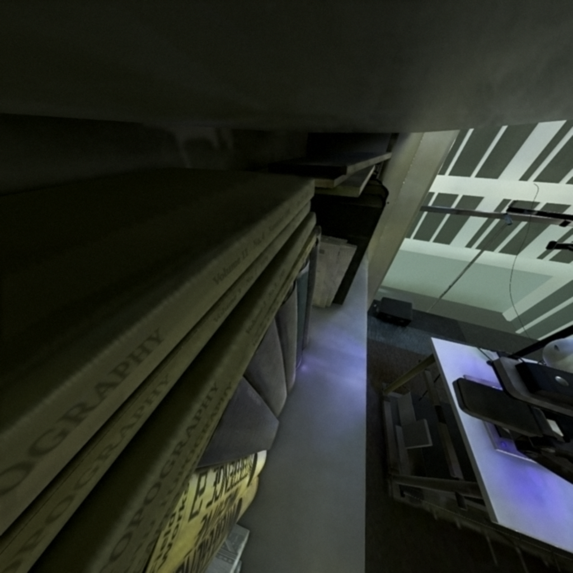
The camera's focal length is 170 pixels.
depth of the surface at x=215, y=145
In cm, please. Answer: About 23.3 centimeters.
Estimate how far from the lens the black case at x=391, y=314 is. In cm, please. Answer: Around 180.4 centimeters.
dist the black case at x=391, y=314 to the surface at x=215, y=145? In cm, please. Answer: About 205.0 centimeters apart.
Taking the grey volume at x=226, y=442 as the reference, how far behind it is the pale journal at x=342, y=268 in depth? In cm, please. Answer: Around 21.0 centimeters deeper.
Between the surface at x=432, y=156 and the surface at x=272, y=570, what's closest to the camera? Answer: the surface at x=272, y=570
